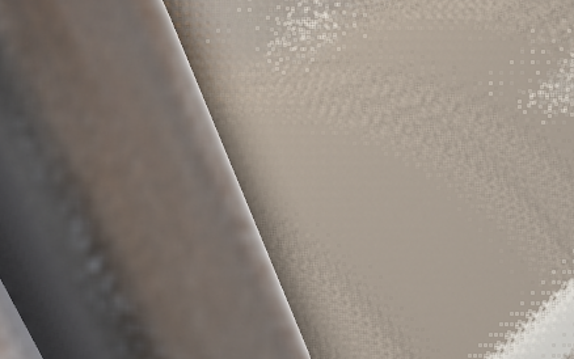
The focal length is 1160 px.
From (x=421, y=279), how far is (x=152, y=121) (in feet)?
0.07

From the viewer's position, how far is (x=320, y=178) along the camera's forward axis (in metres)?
0.05

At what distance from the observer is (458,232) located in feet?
0.17

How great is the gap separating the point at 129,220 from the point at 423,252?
2.1 cm

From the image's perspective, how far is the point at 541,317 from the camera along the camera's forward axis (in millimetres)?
58

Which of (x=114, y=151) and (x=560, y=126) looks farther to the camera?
(x=560, y=126)

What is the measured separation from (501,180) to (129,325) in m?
0.03

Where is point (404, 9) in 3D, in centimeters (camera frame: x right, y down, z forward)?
(0.5, -0.7, 4.8)

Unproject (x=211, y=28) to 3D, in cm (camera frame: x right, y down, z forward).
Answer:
(-0.3, -0.5, 4.2)

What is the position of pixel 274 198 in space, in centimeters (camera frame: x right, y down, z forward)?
(0.0, 0.1, 4.5)

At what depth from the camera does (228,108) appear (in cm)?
4.3

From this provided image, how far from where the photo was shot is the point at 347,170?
0.05m

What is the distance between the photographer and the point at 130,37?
0.03 meters

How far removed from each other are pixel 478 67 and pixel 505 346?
1.4 cm

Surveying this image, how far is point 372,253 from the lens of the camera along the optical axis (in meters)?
0.05

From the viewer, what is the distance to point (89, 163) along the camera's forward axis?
0.104 ft

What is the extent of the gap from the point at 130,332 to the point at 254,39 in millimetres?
15

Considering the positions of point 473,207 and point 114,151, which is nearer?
point 114,151

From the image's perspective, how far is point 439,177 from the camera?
51 millimetres
